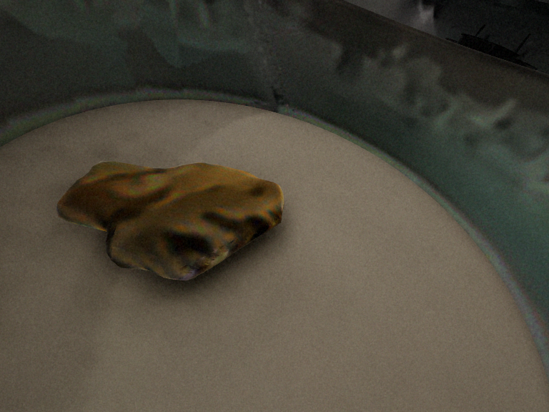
The distance separating the golden-brown food seen at (201, 201) and pixel (348, 137) is roughly 0.16m.
The actual distance between pixel (72, 69) and pixel (526, 310) is close to 0.23m.
The distance separating pixel (62, 14) and pixel (161, 40) is roughly 0.05m.
The straight-line distance between pixel (375, 17) and pixel (118, 294) is 0.22m.
Along the camera's viewing axis, the golden-brown food seen at (201, 201) is 0.07m out.
Of the two, pixel (526, 310) and pixel (161, 40), the one nearest the camera is pixel (526, 310).
The depth at pixel (375, 17) is 0.17m.
